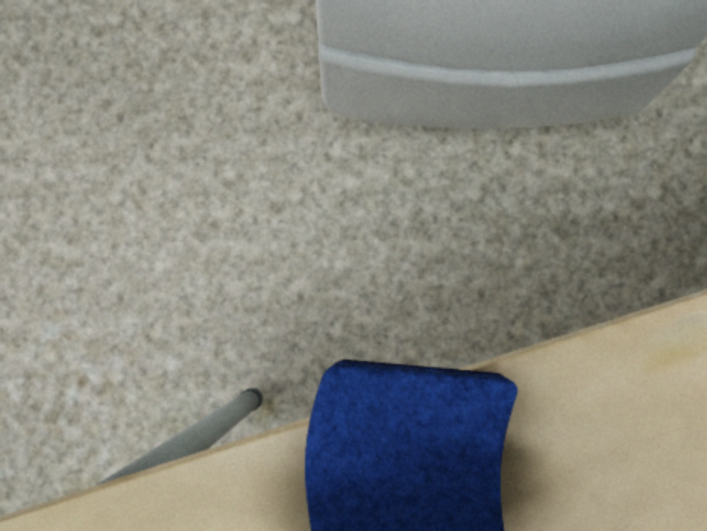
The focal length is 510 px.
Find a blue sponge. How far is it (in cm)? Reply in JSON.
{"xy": [399, 498], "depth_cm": 16.7}
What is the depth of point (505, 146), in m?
0.644
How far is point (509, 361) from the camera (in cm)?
19.0
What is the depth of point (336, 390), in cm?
16.8
